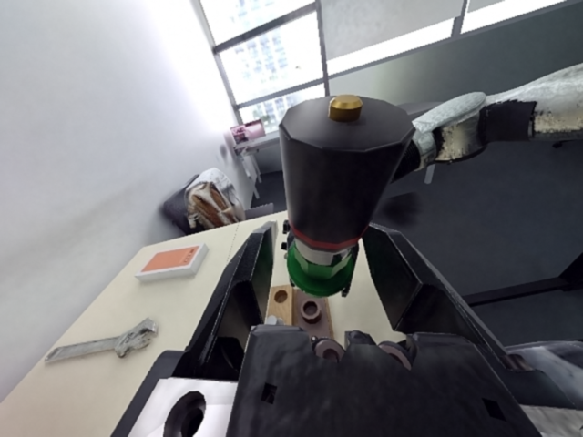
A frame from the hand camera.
Is the point at (84, 236) or the silver adjustable wrench near (129, 342) the nearer one? Answer in a sentence.
Measured from the camera, the closer of the point at (84, 236) and the silver adjustable wrench near (129, 342) is the silver adjustable wrench near (129, 342).

Report the depth value at the green flanged cylinder near (333, 283). Give it in cm. Answer in a sentence.
The camera is separated from the green flanged cylinder near (333, 283) by 10.4 cm.

The point at (429, 200) from the silver adjustable wrench near (129, 342), distance, in cm? Answer in a sentence.
The segment joining the point at (429, 200) and the silver adjustable wrench near (129, 342) has a length of 211.4 cm.

How much distance lies between the green flanged cylinder near (333, 283) and the orange white phone box near (183, 265), point to point, in cm? Answer in a sentence.
The green flanged cylinder near (333, 283) and the orange white phone box near (183, 265) are 50.0 cm apart.

